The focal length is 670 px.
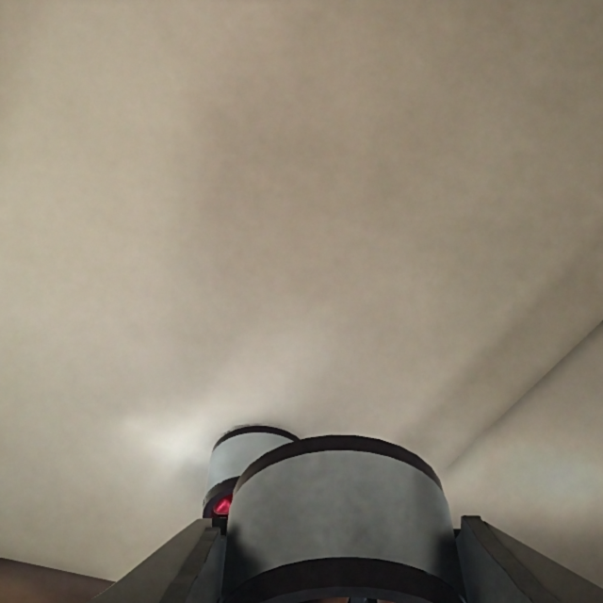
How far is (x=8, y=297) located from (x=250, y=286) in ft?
0.231

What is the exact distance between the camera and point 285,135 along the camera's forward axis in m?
0.162

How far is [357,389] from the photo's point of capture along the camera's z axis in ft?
0.702

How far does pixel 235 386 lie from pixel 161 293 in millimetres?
42

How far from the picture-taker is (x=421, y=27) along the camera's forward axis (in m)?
0.146

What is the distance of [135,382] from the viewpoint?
213mm

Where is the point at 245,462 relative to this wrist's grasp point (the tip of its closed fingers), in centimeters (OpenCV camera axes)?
(-2.4, 1.2, 10.6)

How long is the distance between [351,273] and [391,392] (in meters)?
0.049

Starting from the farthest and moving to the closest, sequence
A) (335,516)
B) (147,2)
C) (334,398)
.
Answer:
(334,398)
(147,2)
(335,516)

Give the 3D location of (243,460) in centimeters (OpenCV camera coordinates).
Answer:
(-1.8, 5.0, 21.1)

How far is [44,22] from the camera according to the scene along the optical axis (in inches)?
5.77

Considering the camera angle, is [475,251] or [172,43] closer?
[172,43]

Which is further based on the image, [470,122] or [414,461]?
[470,122]

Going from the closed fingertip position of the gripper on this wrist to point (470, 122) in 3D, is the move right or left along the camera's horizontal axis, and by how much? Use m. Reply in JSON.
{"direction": "right", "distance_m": 0.035}

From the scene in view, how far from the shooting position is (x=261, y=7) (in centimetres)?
14.4

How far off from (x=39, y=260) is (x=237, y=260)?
0.055 m

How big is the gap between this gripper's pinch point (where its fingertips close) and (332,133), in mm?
98

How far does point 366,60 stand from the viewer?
151mm

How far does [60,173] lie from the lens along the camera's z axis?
0.169m

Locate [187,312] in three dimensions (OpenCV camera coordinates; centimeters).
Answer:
(-3.4, 0.3, 19.5)

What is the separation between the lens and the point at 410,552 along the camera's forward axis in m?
0.086

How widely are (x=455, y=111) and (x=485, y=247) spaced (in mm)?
40

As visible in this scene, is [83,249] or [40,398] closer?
[83,249]

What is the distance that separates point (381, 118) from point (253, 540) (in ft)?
0.346

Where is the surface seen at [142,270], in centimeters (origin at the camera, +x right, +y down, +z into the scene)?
(-4.4, -0.9, 18.7)

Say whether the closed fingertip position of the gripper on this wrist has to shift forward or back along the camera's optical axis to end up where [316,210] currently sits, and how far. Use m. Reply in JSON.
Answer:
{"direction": "forward", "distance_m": 0.070}

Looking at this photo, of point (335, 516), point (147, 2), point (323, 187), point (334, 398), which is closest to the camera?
point (335, 516)
